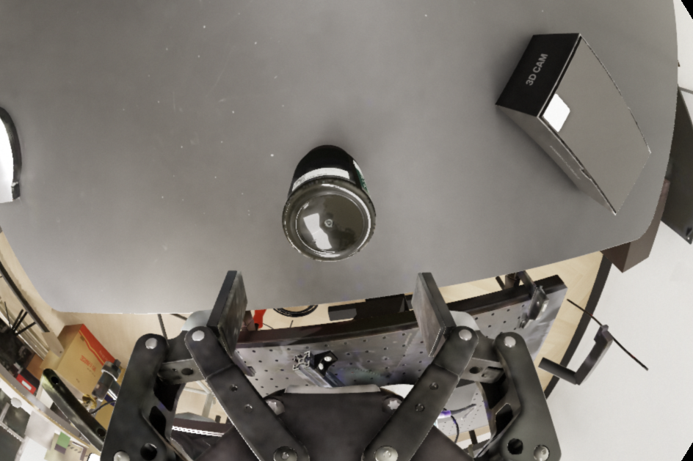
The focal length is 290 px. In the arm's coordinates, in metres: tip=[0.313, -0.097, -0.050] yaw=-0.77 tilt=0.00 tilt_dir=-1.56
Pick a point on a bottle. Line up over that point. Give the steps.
Bottle: at (311, 209)
Spot straight below the gripper: (329, 226)
Offset right in the image: about -0.011 m
Offset up in the image: about 0.013 m
Image right, in the arm's axes = (cos(yaw), sin(yaw)) = (cos(-0.77), sin(-0.77)) = (0.718, -0.696)
Image up, in the arm's axes = (-sin(yaw), cos(yaw)) = (0.696, 0.718)
Move = offset right * image right + offset up * image up = -0.011 * (0.718, -0.696) + 0.013 * (0.696, 0.718) = (0.001, 0.017) m
Target = tip + move = (0.313, -0.097) + (0.001, 0.017) = (0.314, -0.080) m
Length of the move = sqrt(0.001^2 + 0.017^2) = 0.017 m
Lined up before the move (within 0.02 m)? 0.017 < 0.02, so yes
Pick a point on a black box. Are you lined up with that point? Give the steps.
Black box: at (534, 69)
Spot straight below the gripper: (329, 226)
Offset right in the image: about 0.198 m
Offset up in the image: about 0.131 m
Image right, in the arm's axes = (cos(yaw), sin(yaw)) = (cos(-0.77), sin(-0.77)) = (0.718, -0.696)
Image up, in the arm's axes = (-sin(yaw), cos(yaw)) = (0.696, 0.718)
Move = offset right * image right + offset up * image up = 0.198 * (0.718, -0.696) + 0.131 * (0.696, 0.718) = (0.233, -0.044) m
Target = tip + move = (0.313, -0.097) + (0.233, -0.044) = (0.546, -0.141) m
Length of the move = sqrt(0.233^2 + (-0.044)^2) = 0.237 m
Lined up (within 0.02 m)? 0.237 >= 0.02, so no
